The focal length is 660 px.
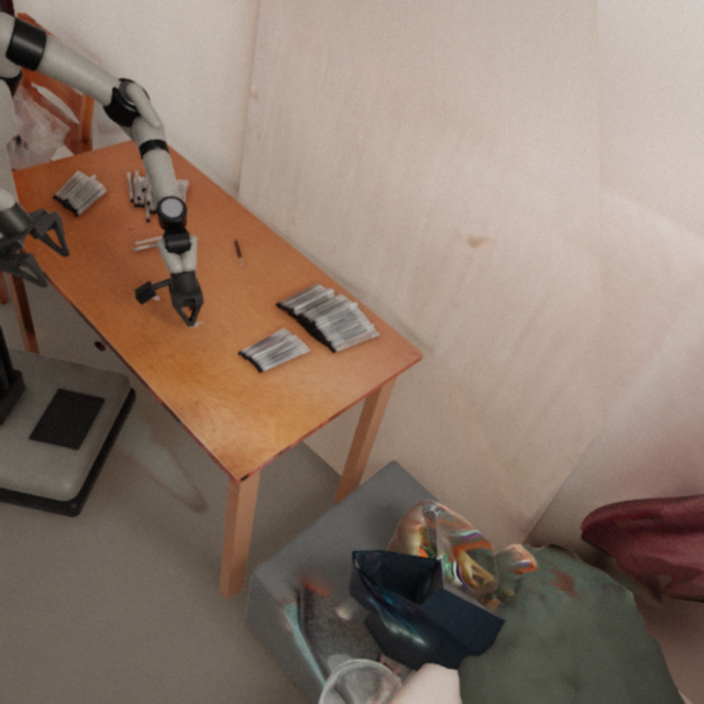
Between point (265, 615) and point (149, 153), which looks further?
point (265, 615)

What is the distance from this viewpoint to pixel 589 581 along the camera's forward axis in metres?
1.55

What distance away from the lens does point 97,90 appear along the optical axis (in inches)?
56.33

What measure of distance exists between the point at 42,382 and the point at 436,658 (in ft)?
4.75

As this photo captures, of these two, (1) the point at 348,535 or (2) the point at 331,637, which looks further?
(1) the point at 348,535

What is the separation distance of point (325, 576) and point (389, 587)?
0.20 m

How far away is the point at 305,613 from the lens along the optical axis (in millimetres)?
1607

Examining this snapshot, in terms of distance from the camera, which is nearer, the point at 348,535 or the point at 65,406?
the point at 348,535

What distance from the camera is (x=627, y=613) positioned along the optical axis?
5.032 feet

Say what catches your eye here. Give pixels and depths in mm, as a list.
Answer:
- dark blue container (410, 613): 1431 mm

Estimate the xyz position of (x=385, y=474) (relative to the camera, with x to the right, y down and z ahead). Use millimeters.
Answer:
(98, 359, 1925)

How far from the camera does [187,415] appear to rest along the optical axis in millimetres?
1432

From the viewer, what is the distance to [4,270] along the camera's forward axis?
115.9 cm

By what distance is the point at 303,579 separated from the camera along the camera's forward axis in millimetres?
1665

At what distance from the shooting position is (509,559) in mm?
1622

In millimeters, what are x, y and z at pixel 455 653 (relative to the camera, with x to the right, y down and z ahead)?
(233, 677, 1474)

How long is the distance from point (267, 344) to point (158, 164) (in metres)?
0.48

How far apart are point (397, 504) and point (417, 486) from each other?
9.0 cm
